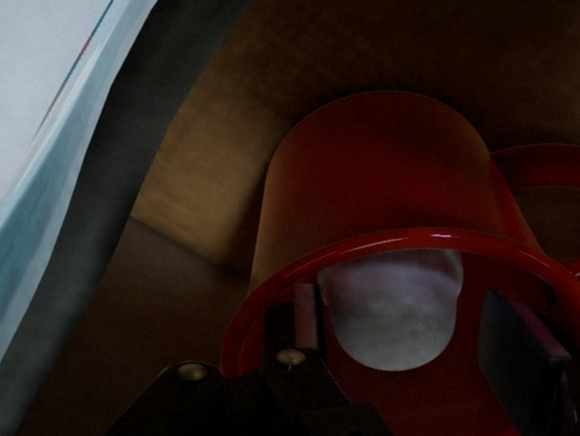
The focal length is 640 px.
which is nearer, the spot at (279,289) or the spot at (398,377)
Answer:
The spot at (279,289).
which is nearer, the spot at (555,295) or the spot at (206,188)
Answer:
The spot at (555,295).
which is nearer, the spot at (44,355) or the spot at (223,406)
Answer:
The spot at (44,355).
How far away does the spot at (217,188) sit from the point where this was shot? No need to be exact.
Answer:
22 centimeters.
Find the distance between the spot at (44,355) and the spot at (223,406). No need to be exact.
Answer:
9 centimeters.
